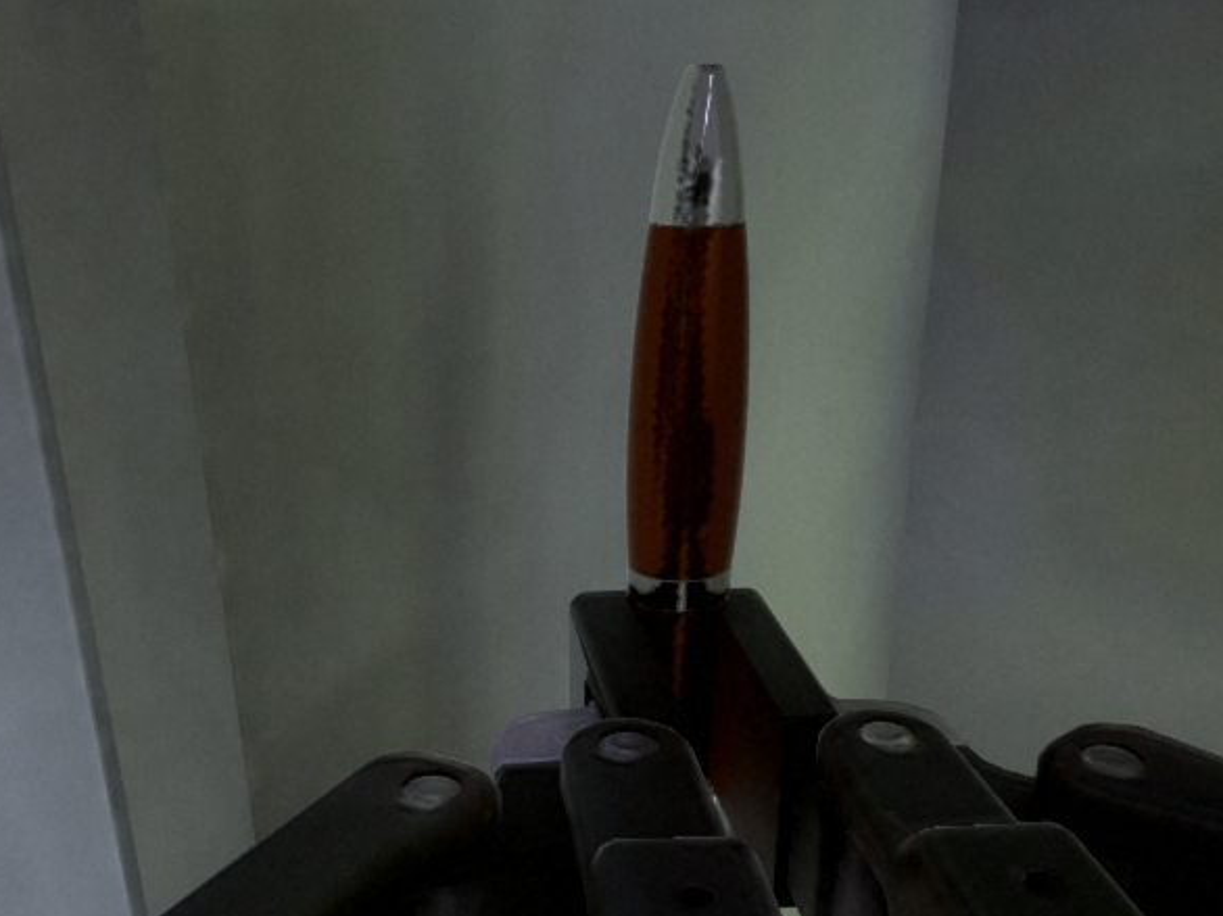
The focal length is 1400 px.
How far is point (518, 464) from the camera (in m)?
0.188
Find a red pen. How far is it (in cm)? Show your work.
Position in the image: (670, 518)
Edges: (626, 425), (747, 432)
Apparent size = sqrt((747 - 626)^2 + (432 - 425)^2) = 121 px
Actual size: about 1.3 cm
Distance from the camera = focal length * actual size / apparent size = 1400 * 1.3 / 121 = 15.0 cm
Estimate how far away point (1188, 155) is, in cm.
33.9
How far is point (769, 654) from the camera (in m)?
0.150
